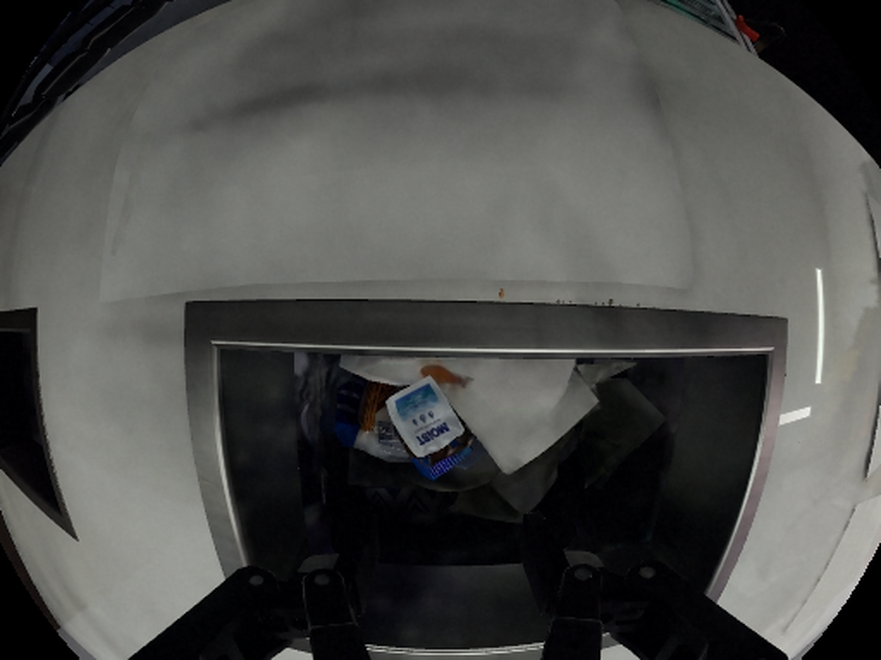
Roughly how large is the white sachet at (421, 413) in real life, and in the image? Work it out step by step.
Real span ≈ 5.5 cm
Endpoints: (407, 388), (441, 448)
Span in pixels = √((441 − 407)² + (448 − 388)²) = 69 px
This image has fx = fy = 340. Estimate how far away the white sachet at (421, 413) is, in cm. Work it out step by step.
Depth = focal length × real span ÷ span in pixels = 340 × 5.5 ÷ 69 = 27.1 cm
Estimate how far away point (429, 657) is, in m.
0.11
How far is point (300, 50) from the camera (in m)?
0.11
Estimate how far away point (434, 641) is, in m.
0.12
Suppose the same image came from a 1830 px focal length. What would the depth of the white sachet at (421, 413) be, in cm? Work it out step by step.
Depth = focal length × real span ÷ span in pixels = 1830 × 5.5 ÷ 69 = 145.9 cm
